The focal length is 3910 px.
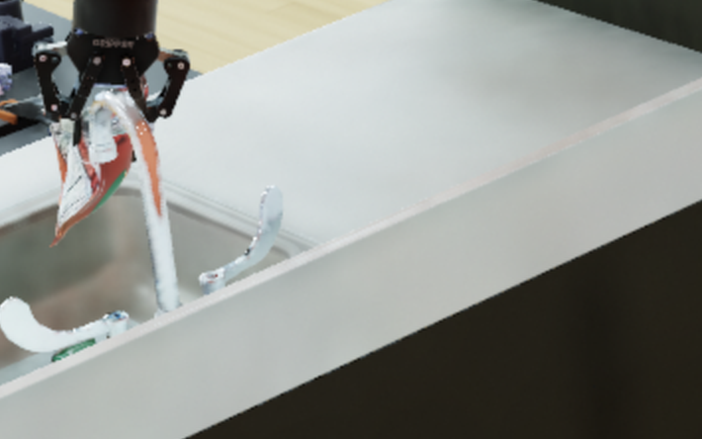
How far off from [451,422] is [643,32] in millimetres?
653

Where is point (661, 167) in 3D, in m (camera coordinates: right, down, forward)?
(0.277, -0.047, 3.500)

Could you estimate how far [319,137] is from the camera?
3764 millimetres

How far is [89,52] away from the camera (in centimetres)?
342.8

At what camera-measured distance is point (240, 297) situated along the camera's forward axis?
3.220 meters

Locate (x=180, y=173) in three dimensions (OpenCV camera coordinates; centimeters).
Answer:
(-16.2, -4.4, 372.1)

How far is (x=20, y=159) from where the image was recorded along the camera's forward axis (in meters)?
3.795

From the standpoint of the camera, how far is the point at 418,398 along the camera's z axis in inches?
133.02

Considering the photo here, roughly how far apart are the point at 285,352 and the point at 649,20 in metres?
0.787

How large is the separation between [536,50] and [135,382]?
87.3 cm

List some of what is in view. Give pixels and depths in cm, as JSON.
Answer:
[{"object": "faucet handle", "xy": [44, 341], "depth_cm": 325.9}, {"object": "faucet spout", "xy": [99, 125], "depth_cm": 331.3}]

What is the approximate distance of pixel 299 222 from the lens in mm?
3586

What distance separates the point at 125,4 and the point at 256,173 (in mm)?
361

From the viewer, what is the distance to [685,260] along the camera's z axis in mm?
3548

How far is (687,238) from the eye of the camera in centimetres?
354.3
